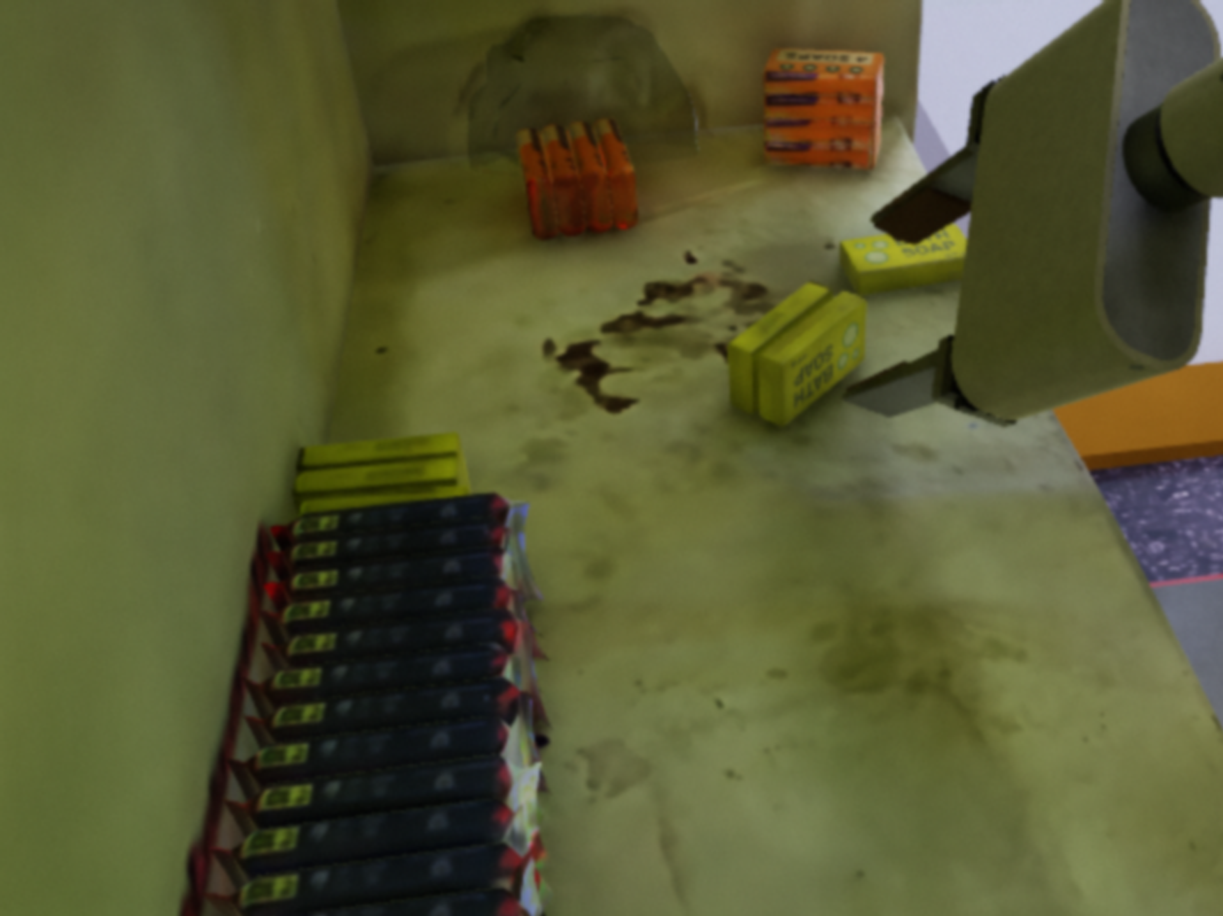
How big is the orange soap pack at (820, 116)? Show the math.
Actual span ≈ 7.0 cm
Edges: (818, 167), (824, 50)
Span in the image = √((824 - 818)² + (167 - 50)²) = 117 px
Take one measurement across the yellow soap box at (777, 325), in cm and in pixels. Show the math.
Actual span ≈ 7.2 cm
Edges: (729, 398), (806, 282)
Span in the image = √((806 - 729)² + (398 - 282)²) = 139 px
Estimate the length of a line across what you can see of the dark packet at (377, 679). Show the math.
Actual span ≈ 9.1 cm
Edges: (250, 693), (520, 664)
Span in the image = √((520 - 250)² + (693 - 664)²) = 272 px
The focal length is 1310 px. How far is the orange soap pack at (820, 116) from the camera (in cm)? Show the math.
Depth = focal length · actual span / span in the image = 1310 · 7.0 / 117 = 78.4 cm
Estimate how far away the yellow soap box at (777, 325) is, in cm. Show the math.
Depth = focal length · actual span / span in the image = 1310 · 7.2 / 139 = 67.9 cm
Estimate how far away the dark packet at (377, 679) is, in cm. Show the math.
Depth = focal length · actual span / span in the image = 1310 · 9.1 / 272 = 43.8 cm
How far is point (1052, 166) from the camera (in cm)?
47.9
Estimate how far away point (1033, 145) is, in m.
0.495
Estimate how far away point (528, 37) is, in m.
0.785
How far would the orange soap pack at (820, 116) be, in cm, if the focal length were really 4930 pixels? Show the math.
Depth = focal length · actual span / span in the image = 4930 · 7.0 / 117 = 295.0 cm
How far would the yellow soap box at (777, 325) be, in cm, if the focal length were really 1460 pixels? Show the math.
Depth = focal length · actual span / span in the image = 1460 · 7.2 / 139 = 75.6 cm
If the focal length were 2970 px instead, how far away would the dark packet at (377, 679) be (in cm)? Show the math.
Depth = focal length · actual span / span in the image = 2970 · 9.1 / 272 = 99.4 cm
